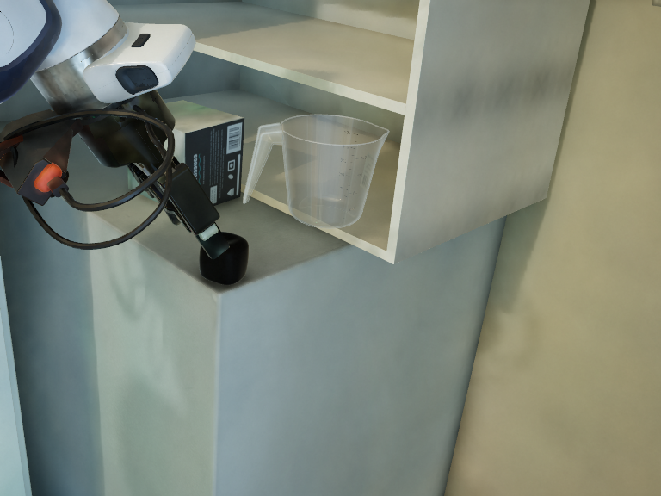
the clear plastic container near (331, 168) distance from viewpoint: 84.8cm
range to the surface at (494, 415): 132.5cm
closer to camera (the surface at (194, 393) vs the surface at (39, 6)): The surface at (39, 6)
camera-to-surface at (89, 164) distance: 107.9cm
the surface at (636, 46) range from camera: 98.0cm
